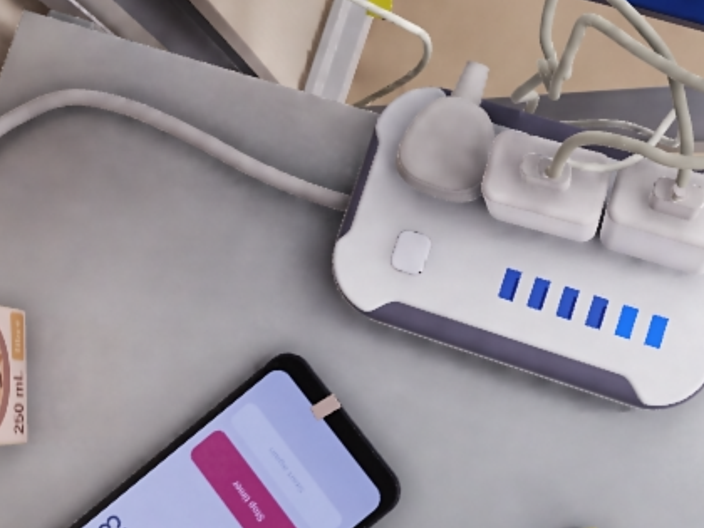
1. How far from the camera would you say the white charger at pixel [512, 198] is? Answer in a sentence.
The white charger at pixel [512, 198] sits 18.5 inches from the camera.
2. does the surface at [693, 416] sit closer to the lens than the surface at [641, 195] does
no
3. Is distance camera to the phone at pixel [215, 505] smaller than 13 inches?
no
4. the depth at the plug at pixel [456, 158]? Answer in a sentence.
The depth at the plug at pixel [456, 158] is 20.1 inches.
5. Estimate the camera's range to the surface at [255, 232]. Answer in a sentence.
Measured from the camera, the surface at [255, 232] is 22.3 inches away.
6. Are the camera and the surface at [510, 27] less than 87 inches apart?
yes
